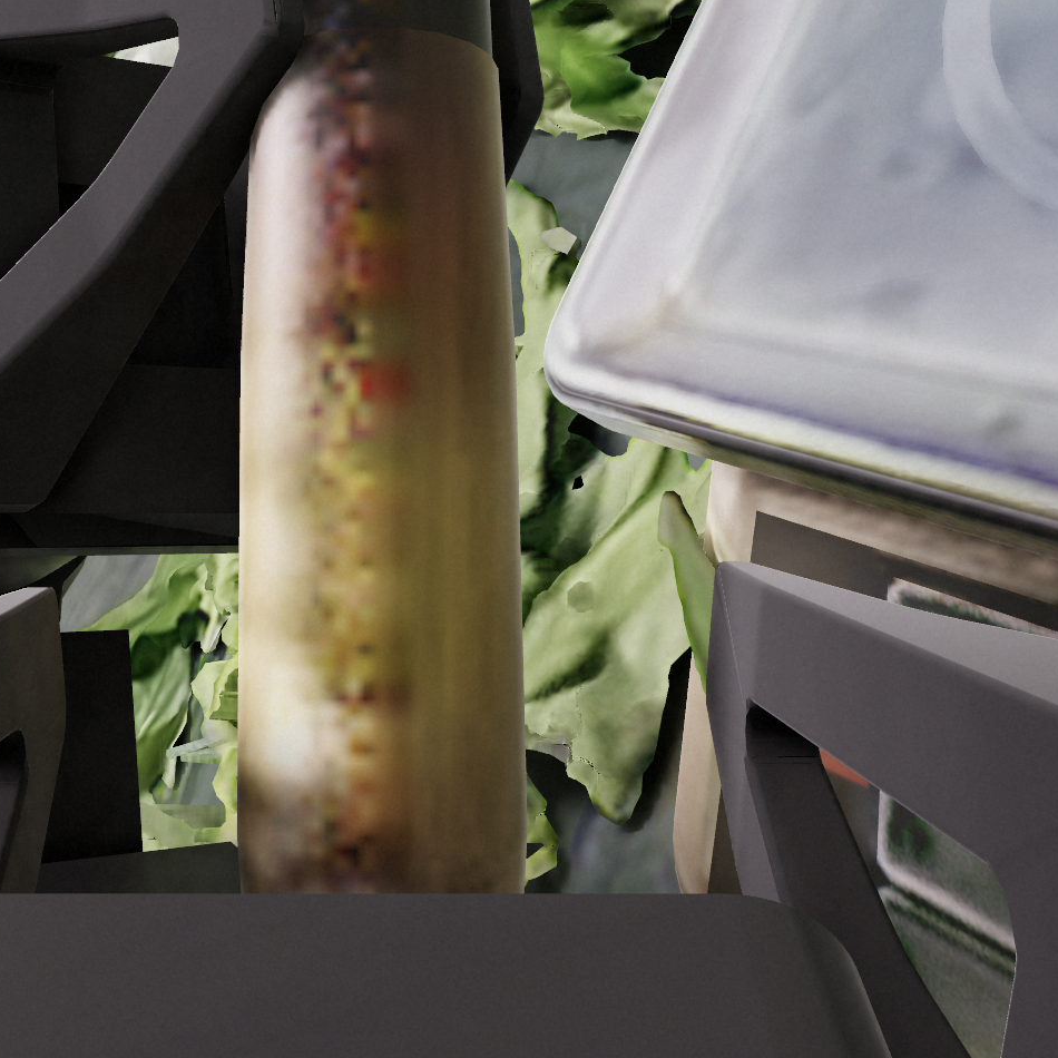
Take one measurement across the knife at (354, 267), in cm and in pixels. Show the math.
Real size ≈ 2.4 cm
Edge pixels: (245, 267), (510, 267)
Size in the image = 510 − 245 = 265 px
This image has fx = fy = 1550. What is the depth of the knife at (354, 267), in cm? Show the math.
Depth = focal length × real size ÷ size in the image = 1550 × 2.4 ÷ 265 = 14.0 cm
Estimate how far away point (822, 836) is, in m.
0.12
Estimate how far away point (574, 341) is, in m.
0.32
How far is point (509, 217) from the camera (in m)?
0.58
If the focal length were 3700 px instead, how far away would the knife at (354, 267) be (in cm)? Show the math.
Depth = focal length × real size ÷ size in the image = 3700 × 2.4 ÷ 265 = 33.5 cm
